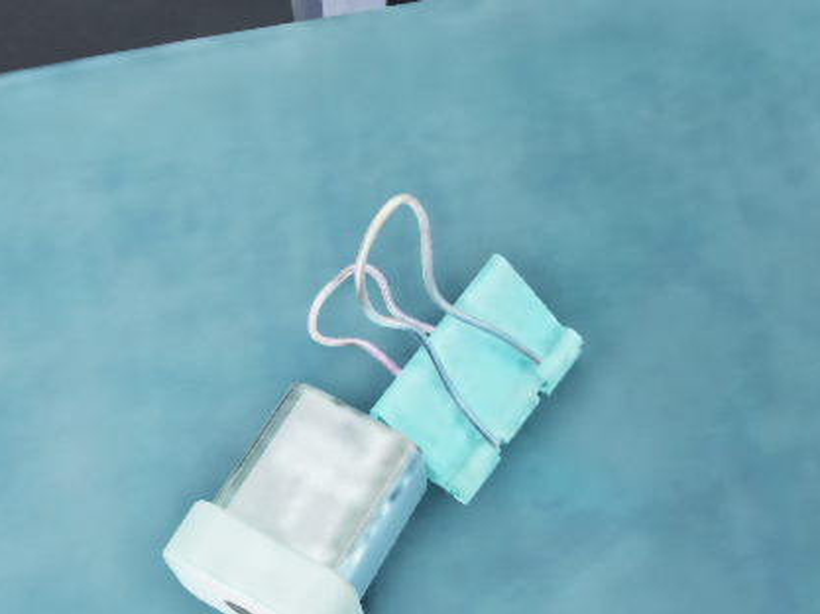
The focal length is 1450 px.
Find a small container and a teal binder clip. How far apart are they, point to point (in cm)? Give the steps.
Small container: pixel (319, 500), depth ≈ 20.2 cm
Teal binder clip: pixel (480, 394), depth ≈ 21.9 cm
Gap across the image ≈ 2.8 cm
Depth gap = 21.9 − 20.2 = 1.7 cm
Distance = √(gap across the image² + depth gap²) = √(2.8² + 1.7²) = 3.3 cm
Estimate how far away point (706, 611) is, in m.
0.214
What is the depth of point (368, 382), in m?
0.230
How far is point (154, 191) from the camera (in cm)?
24.4
